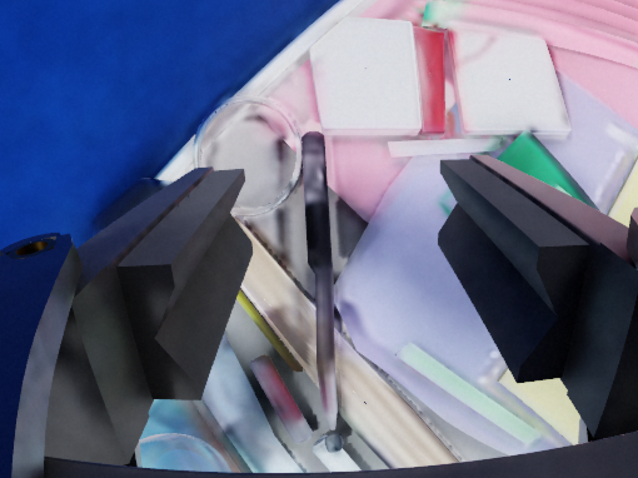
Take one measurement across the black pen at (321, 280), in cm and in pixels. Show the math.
Physical size ≈ 13.5 cm
Edges: (311, 131), (331, 428)
Size in the image = √((331 − 311)² + (428 − 131)²) = 298 px
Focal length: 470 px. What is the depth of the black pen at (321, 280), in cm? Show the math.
Distance = focal length × physical size ÷ size in the image = 470 × 13.5 ÷ 298 = 21.3 cm
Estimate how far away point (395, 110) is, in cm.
21.1
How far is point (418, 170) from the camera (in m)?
0.22
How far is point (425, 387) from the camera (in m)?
0.21
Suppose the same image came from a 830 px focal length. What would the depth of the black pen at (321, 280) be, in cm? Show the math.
Distance = focal length × physical size ÷ size in the image = 830 × 13.5 ÷ 298 = 37.6 cm
